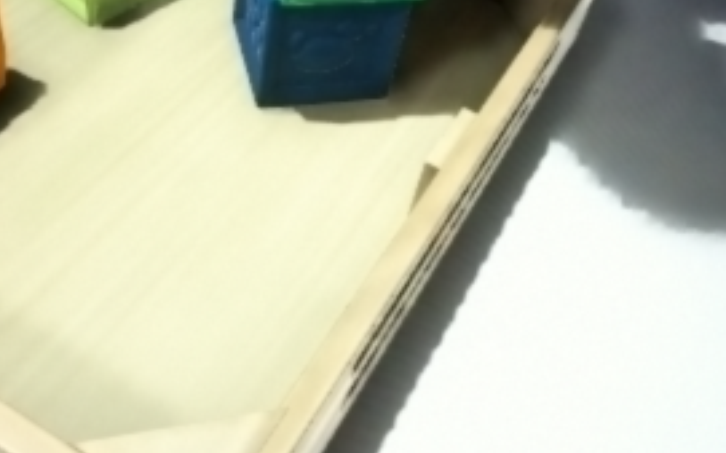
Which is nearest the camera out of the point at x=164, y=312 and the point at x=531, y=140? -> point at x=164, y=312
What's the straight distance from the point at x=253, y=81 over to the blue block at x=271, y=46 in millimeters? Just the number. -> 31
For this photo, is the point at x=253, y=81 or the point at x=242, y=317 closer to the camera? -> point at x=242, y=317
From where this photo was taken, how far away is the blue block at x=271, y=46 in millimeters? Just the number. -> 318
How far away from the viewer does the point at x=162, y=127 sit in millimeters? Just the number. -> 327
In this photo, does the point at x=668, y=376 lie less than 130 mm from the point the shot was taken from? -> no
